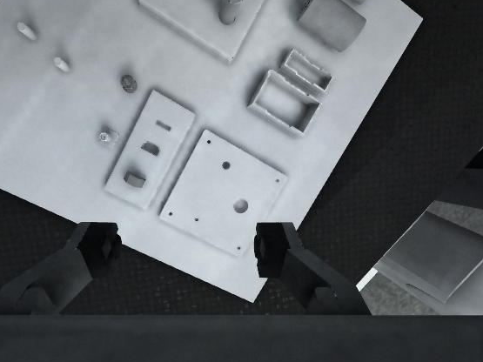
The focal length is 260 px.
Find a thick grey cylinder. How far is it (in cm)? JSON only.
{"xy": [340, 25], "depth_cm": 24.8}
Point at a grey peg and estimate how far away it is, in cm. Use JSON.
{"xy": [227, 5], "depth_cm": 22.3}
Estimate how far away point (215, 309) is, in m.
0.330
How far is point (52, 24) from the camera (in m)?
0.247
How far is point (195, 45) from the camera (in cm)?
26.5
